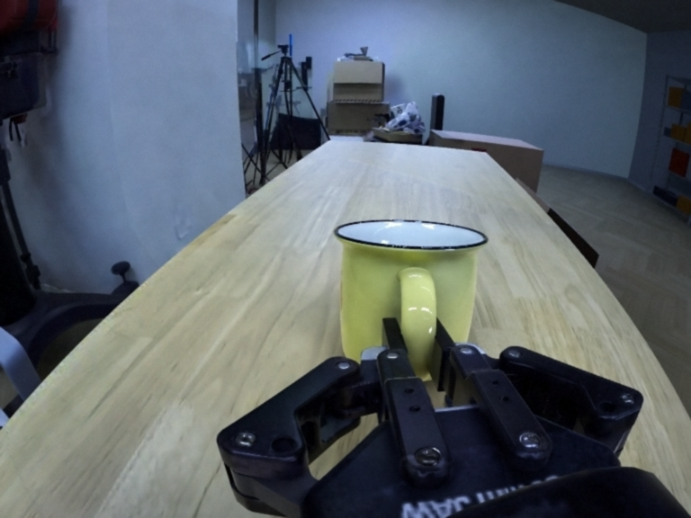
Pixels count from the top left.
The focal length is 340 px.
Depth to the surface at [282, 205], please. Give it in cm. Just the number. 51.8
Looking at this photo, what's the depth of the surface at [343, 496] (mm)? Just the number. 62
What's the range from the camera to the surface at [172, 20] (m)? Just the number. 1.051
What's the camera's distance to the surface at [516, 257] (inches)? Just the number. 14.8
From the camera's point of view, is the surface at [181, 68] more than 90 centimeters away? Yes
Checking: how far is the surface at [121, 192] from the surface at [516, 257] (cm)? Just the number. 122.4
